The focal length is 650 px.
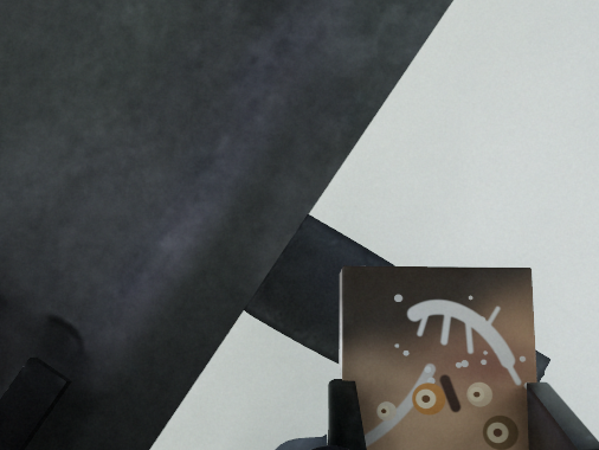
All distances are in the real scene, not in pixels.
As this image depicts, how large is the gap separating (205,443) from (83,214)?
87.6 centimetres

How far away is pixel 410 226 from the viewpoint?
26.0cm

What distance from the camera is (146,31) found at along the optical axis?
111.7 cm

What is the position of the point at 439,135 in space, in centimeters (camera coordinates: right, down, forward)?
(5.8, -3.7, 26.7)

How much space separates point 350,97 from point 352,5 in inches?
6.66

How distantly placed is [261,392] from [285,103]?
0.885m

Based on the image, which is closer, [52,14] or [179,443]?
[179,443]

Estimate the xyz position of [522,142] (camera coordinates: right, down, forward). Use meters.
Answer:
(0.092, -0.034, 0.267)

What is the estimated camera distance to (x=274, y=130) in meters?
1.084

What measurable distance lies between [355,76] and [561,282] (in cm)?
88.9

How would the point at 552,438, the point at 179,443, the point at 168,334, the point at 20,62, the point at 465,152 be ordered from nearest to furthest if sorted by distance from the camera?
the point at 552,438 < the point at 179,443 < the point at 465,152 < the point at 168,334 < the point at 20,62

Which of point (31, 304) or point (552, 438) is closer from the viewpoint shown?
point (552, 438)

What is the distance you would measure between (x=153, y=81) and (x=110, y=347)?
1.442 feet

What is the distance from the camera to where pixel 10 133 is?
108.5 cm

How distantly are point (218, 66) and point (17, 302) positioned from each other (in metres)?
0.496

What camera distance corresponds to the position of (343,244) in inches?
10.19

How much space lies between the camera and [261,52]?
111.0cm

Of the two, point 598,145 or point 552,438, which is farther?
point 598,145

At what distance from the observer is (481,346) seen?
0.533 ft

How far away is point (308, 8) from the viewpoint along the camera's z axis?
3.689 ft

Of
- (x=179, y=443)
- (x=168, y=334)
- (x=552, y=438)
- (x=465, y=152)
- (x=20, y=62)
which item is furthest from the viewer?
(x=20, y=62)

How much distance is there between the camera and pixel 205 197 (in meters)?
1.064

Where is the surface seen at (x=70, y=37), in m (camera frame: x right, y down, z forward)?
(-0.386, -0.317, 1.116)
